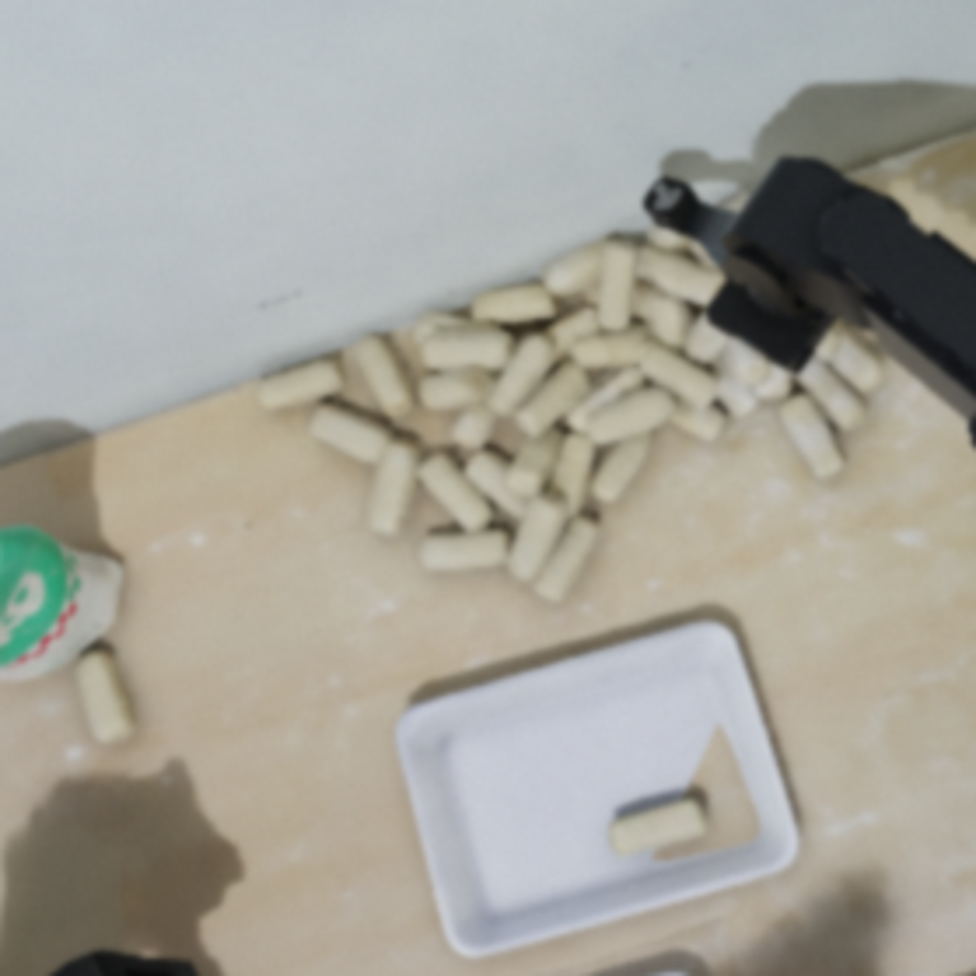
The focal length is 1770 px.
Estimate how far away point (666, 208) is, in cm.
111.5
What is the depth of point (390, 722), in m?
1.248
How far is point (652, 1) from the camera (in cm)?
98.9
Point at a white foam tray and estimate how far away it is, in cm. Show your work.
Pixel: (501, 823)
Edges: (419, 838), (768, 738)
Apparent size = √((768 − 419)² + (838 − 738)²) = 363 px
True size ≈ 24.4 cm
Depth = focal length × true size / apparent size = 1770 × 24.4 / 363 = 119.0 cm
